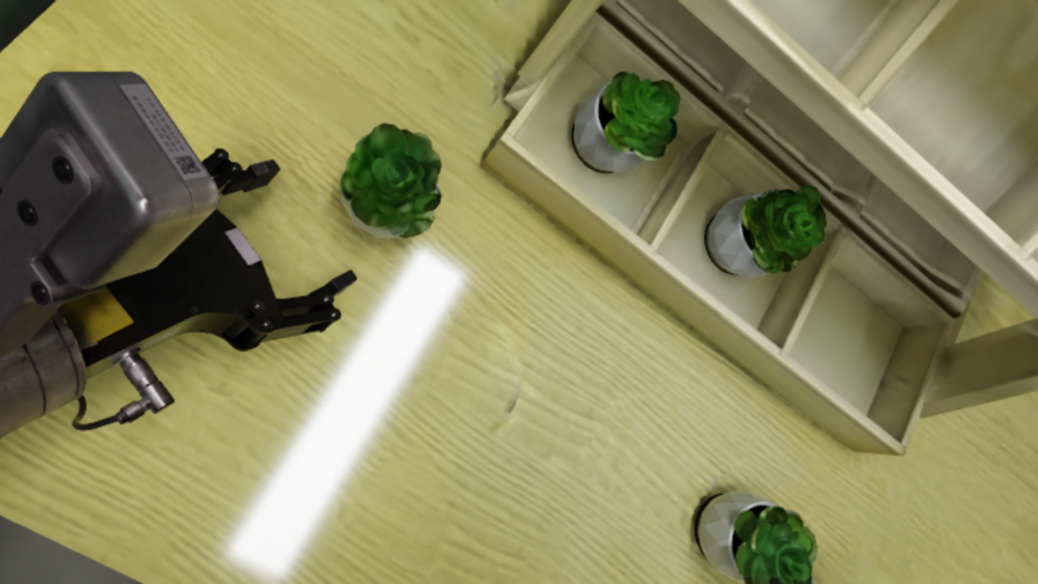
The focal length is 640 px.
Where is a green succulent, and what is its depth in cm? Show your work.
Position in the image: (403, 207)
Opposite edges: (375, 237), (408, 130)
Span in pixels = √((408 − 375)² + (237 − 130)²) = 112 px
Actual span ≈ 7.4 cm
Depth = focal length × actual span ÷ span in pixels = 640 × 7.4 ÷ 112 = 42.3 cm
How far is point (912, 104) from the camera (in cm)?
37.7
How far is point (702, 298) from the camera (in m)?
0.467
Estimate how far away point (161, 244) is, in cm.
16.8
